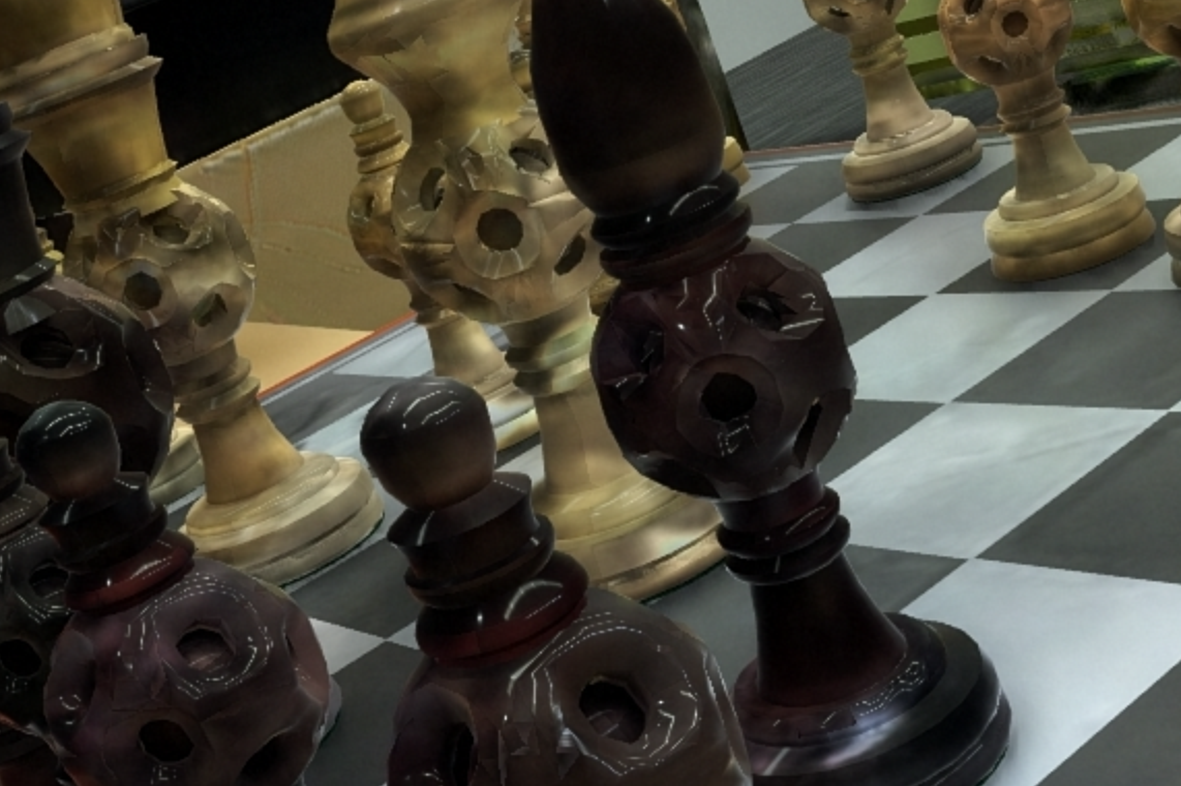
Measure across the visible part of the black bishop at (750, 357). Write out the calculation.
Physical size ≈ 2.2 cm
Endpoints: (602, 406), (841, 328)
Apparent size = √((841 - 602)² + (406 - 328)²) = 251 px
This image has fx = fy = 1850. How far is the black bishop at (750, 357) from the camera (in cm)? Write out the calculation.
Depth = focal length · physical size / apparent size = 1850 · 2.2 / 251 = 16.2 cm
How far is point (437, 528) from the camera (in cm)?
10.2
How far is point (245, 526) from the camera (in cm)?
30.3
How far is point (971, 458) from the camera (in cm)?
25.1
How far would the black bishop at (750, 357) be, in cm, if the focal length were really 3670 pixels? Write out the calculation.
Depth = focal length · physical size / apparent size = 3670 · 2.2 / 251 = 32.2 cm
